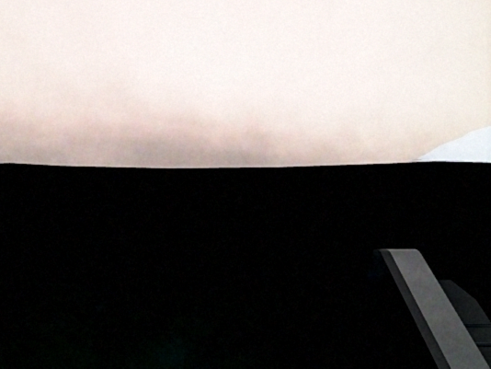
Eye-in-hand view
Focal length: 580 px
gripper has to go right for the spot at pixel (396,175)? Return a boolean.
True

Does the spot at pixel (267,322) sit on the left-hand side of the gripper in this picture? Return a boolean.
False

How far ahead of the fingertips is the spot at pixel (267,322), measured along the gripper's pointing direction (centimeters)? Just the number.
1.7

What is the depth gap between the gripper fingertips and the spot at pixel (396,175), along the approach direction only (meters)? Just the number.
0.016

